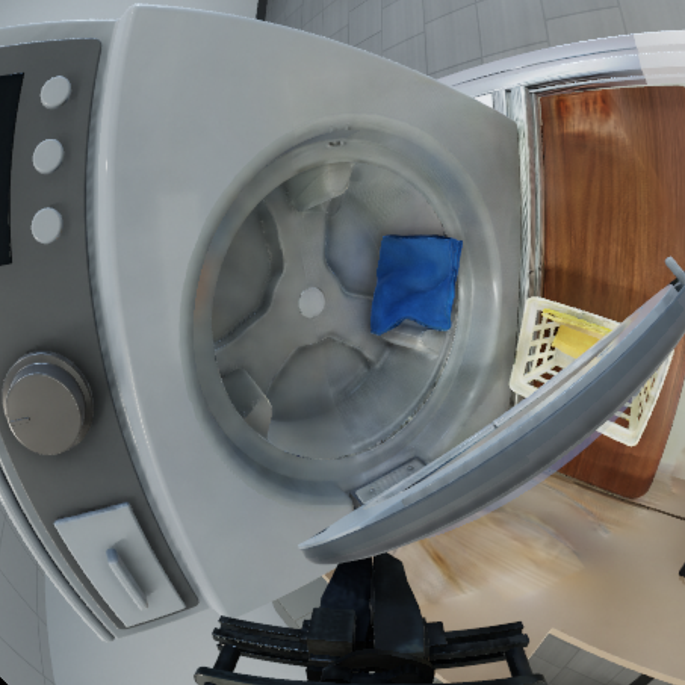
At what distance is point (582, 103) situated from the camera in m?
0.247

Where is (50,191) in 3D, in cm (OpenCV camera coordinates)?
(-13.4, -6.3, 11.6)

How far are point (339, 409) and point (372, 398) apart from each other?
3.5 cm

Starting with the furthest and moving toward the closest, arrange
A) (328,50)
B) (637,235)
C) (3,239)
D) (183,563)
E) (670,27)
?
(670,27), (637,235), (183,563), (328,50), (3,239)

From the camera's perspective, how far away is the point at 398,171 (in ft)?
0.817

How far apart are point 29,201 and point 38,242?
1.9cm

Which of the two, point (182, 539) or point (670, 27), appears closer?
point (182, 539)

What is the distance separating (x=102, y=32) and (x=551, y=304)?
0.385m

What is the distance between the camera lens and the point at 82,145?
119mm

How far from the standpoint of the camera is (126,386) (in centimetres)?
15.1

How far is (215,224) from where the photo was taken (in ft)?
0.514

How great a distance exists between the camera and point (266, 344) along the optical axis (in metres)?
0.307

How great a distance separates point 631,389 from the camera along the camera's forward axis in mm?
61

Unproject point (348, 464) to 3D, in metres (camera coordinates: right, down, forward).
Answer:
(0.003, 0.098, 0.278)

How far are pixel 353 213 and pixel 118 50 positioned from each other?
26.6cm

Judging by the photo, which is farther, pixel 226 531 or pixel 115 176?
pixel 226 531

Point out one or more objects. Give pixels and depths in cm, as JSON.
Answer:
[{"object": "blue rag", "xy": [404, 285], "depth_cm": 34.7}, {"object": "washing machine dial", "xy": [38, 422], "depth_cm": 11.8}, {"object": "washing machine soap drawer", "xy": [111, 558], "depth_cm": 14.9}, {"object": "round washing machine door", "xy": [613, 384], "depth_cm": 6.2}, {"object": "white plastic basket", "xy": [564, 360], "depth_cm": 33.8}]

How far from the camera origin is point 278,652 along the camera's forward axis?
0.271ft
